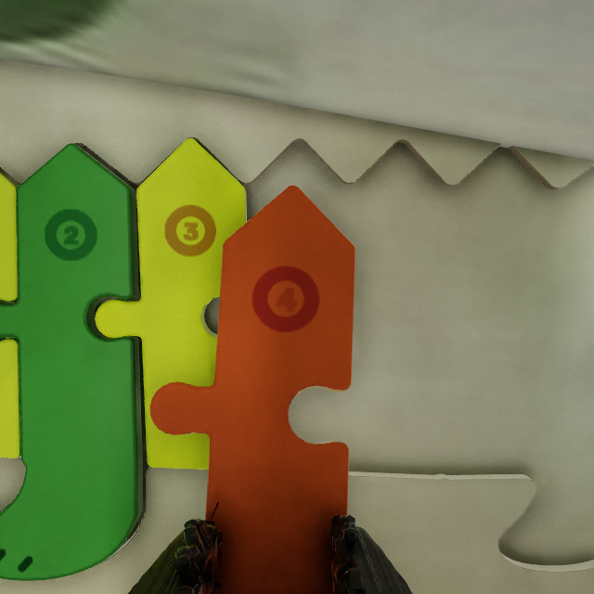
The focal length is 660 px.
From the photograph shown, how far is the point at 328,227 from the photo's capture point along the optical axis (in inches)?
4.12

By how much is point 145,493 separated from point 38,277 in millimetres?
50

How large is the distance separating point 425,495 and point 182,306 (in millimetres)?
65

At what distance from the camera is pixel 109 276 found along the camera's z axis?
0.433 feet

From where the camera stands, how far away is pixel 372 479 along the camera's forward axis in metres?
0.139

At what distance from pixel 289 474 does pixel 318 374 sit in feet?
0.050

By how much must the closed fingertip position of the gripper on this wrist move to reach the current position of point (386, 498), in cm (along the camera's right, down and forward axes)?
(2.2, 0.5, 4.3)

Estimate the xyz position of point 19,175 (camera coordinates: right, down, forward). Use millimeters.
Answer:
(-56, -25, 134)

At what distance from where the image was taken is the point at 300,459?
9.7cm

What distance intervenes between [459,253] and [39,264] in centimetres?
8.7

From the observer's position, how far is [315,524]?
0.095 meters

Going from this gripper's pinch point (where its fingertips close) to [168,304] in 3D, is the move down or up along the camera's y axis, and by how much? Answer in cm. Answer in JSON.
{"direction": "up", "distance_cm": 3.6}

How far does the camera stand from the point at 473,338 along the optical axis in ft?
0.465

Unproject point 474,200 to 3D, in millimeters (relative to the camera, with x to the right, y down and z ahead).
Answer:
(38, -20, 140)

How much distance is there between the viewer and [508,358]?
14.2cm

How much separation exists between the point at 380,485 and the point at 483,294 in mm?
46

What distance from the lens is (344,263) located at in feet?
0.340

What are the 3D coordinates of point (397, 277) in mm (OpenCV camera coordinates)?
(21, -4, 140)

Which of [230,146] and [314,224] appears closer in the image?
[314,224]

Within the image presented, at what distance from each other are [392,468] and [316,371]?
52 mm

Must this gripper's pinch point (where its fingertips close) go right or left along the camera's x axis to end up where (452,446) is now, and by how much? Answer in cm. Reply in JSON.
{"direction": "right", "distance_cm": 3.7}

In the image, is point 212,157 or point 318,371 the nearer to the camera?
point 318,371

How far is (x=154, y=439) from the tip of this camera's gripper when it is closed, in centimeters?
4.6

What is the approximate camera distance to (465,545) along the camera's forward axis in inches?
5.53

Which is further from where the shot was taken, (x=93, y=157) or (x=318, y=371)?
(x=93, y=157)
